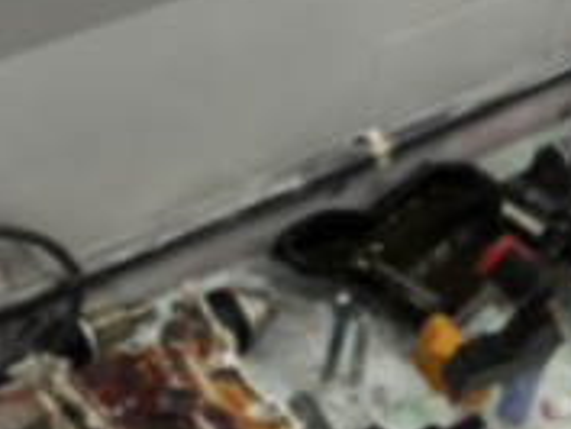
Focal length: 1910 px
Which of the spot at pixel (446, 298) and the spot at pixel (537, 259) is the camera farther from? Answer in a sentence. Of the spot at pixel (446, 298) and the spot at pixel (537, 259), the one with the larger depth is the spot at pixel (446, 298).
Which of the spot at pixel (291, 285) and the spot at pixel (482, 340) is the camera farther from? Answer in a sentence. Of the spot at pixel (291, 285) and the spot at pixel (482, 340), the one with the larger depth is the spot at pixel (291, 285).
Which of the wall pipe seen at (195, 227) and the spot at pixel (59, 8) is the camera farther from? Answer in a sentence. Of the wall pipe seen at (195, 227) and the spot at pixel (59, 8), the one with the larger depth is the wall pipe seen at (195, 227).
What's the distance to the stained metal housing seen at (224, 391) from the camera position in m? No need to be exact. Answer in a sentence. From the lens, the stained metal housing seen at (224, 391) is about 2.6 meters away.
So how far away from us is the spot at pixel (288, 401) in this picture in m? No need to be exact. Answer in a sentence. In this image, the depth of the spot at pixel (288, 401) is roughly 2.8 meters.
